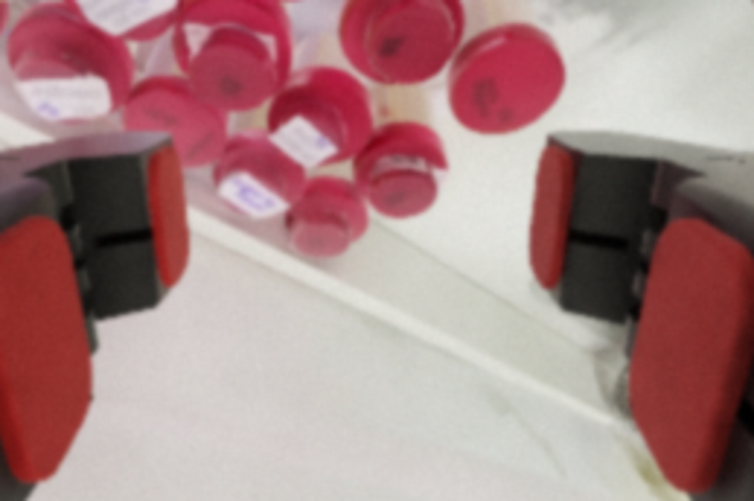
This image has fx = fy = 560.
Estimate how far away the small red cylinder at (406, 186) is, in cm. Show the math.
Real size ≈ 3.7 cm
Opposite edges: (366, 186), (435, 186)
Size in pixels = 435 − 366 = 69 px
Distance = focal length × real size ÷ size in pixels = 560 × 3.7 ÷ 69 = 30.0 cm
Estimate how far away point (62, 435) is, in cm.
8.1
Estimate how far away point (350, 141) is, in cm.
29.9
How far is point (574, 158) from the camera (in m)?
0.126
